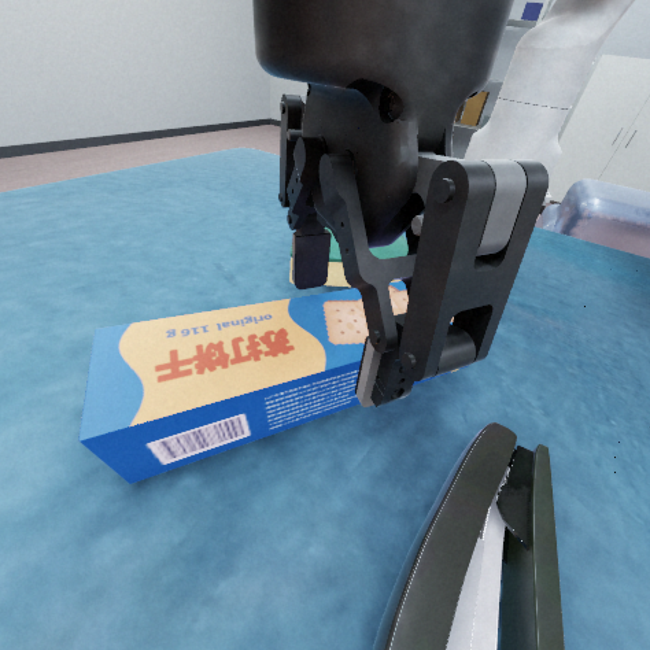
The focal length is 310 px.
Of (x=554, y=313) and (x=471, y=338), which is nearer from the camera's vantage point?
(x=471, y=338)

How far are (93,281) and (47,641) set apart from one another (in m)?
0.222

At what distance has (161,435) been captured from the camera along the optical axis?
13.8cm

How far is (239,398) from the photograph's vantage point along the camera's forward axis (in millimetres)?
141

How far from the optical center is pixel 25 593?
129 millimetres

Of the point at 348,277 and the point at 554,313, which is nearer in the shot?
the point at 348,277

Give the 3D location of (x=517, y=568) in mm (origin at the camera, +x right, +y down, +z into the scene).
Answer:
(78, 96, 132)

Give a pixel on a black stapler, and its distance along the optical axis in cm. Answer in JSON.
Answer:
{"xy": [502, 512], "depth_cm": 13.7}

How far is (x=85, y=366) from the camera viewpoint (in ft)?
0.661

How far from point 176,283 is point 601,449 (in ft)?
1.064

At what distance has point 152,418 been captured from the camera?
0.421 ft

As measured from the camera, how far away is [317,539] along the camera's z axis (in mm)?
147

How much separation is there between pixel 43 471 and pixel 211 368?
93mm

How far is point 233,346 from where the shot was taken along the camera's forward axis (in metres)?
0.159

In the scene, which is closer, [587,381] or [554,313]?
[587,381]

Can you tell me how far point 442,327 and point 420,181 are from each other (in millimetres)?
40

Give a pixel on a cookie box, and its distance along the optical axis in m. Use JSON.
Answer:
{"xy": [222, 357], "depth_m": 0.153}

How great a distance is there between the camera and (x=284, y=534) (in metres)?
0.147

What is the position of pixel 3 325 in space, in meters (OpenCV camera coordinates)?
(-0.214, -0.002, 0.219)
